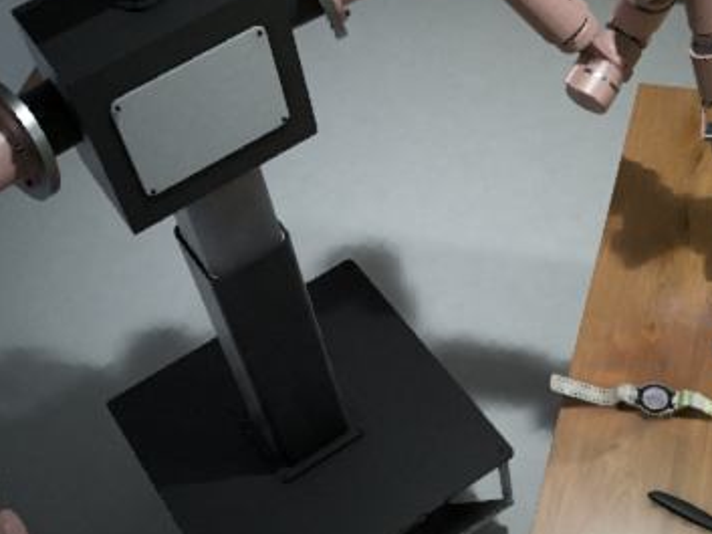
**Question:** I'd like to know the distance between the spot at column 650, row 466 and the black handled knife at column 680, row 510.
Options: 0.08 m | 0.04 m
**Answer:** 0.08 m

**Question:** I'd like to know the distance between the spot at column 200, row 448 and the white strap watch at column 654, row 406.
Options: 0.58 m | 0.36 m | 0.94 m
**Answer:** 0.94 m

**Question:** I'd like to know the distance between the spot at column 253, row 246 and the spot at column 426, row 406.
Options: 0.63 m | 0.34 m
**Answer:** 0.63 m

